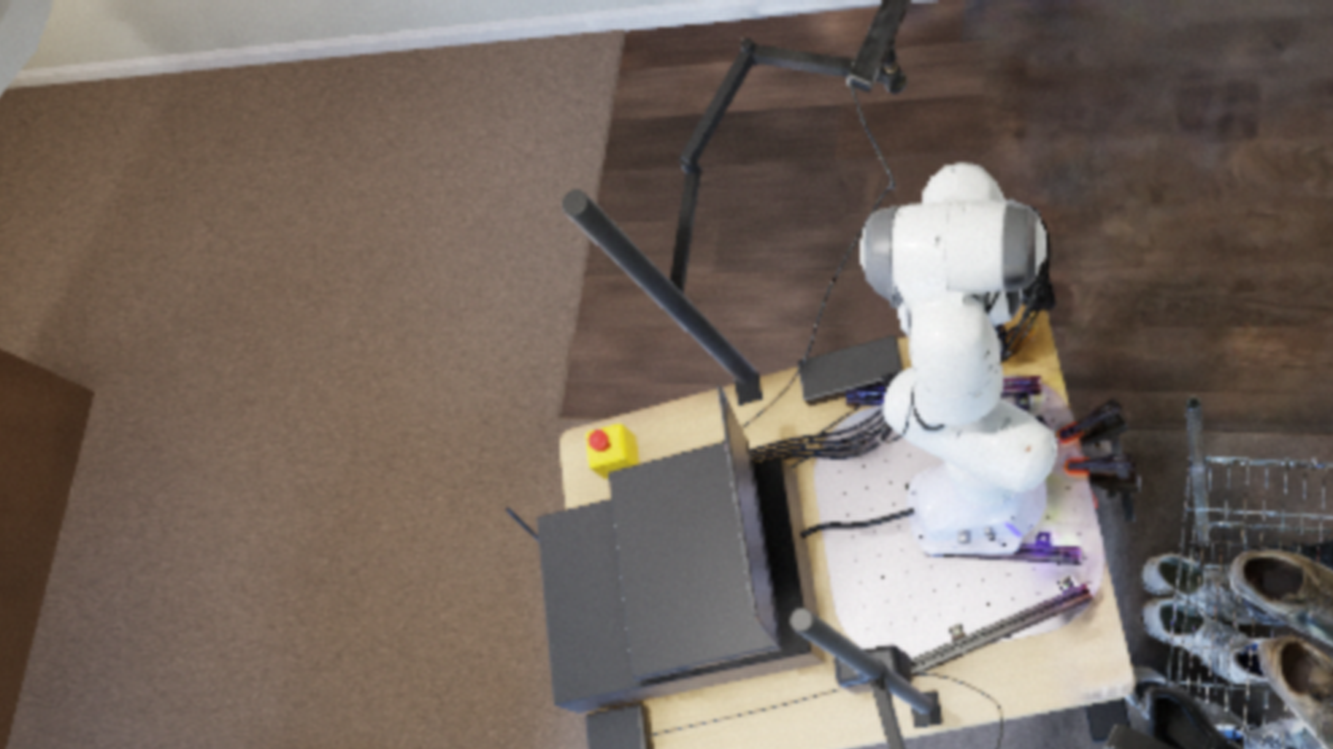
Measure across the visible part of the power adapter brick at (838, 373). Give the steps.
True span ≈ 18.4 cm
Edge pixels: (800, 384), (902, 356)
Span in the image = √((902 - 800)² + (384 - 356)²) = 106 px
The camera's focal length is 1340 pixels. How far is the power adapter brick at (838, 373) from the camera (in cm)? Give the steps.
Distance = focal length · true span / span in the image = 1340 · 18.4 / 106 = 232.6 cm
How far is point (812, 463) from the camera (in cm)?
234.9
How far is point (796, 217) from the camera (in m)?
3.406
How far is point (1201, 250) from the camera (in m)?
3.022
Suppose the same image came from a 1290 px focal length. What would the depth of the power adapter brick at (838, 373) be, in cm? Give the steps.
Distance = focal length · true span / span in the image = 1290 · 18.4 / 106 = 223.9 cm
